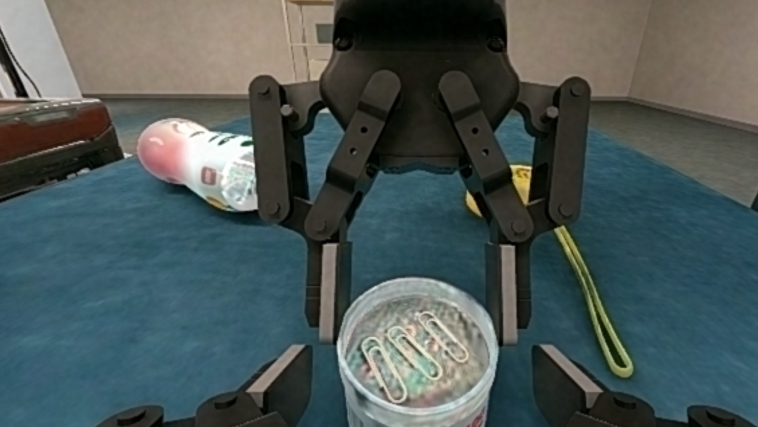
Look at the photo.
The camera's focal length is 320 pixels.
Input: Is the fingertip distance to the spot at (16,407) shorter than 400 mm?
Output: Yes.
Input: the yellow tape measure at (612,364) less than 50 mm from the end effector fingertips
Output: No.
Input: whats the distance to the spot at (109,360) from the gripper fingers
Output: 152 mm.
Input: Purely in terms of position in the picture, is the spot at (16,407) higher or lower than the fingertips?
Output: Lower.
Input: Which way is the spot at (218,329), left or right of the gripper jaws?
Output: Left.
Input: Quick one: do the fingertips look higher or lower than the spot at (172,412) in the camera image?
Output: Higher.
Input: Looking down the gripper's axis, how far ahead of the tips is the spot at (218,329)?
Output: 41 mm.
